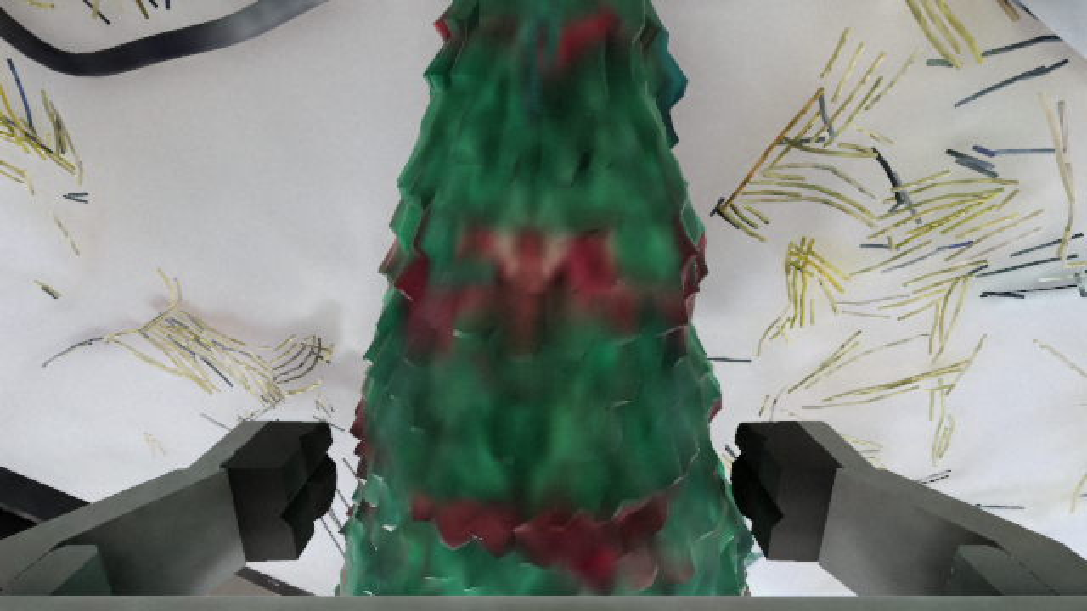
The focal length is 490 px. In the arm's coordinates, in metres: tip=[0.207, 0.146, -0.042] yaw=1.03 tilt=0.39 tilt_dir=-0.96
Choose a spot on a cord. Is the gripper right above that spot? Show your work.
Cord: at (90, 63)
Where the gripper would land: (556, 350)
Error right in the picture ≈ -0.101 m
Error up in the picture ≈ 0.058 m
Picture right, in the arm's axes = (cos(yaw), sin(yaw)) = (cos(1.03), sin(1.03)) = (0.515, 0.857)
Picture up, in the arm's axes = (-sin(yaw), cos(yaw)) = (-0.857, 0.515)
Move = error right × picture right + error up × picture up = -0.101 × (0.515, 0.857) + 0.058 × (-0.857, 0.515) = (-0.102, -0.057) m
Goal = tip + move = (0.207, 0.146) + (-0.102, -0.057) = (0.105, 0.089) m
Distance to move = √((-0.102)² + (-0.057)²) = 0.117 m
Lined up (within 0.02 m)? 0.117 ≥ 0.02, so no
